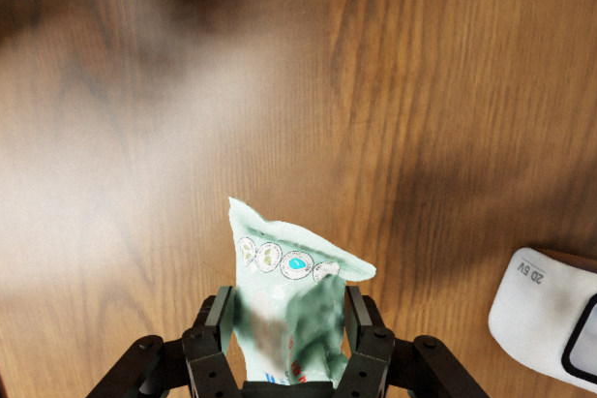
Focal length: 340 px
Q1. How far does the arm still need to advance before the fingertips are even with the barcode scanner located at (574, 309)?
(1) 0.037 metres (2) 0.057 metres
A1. 2

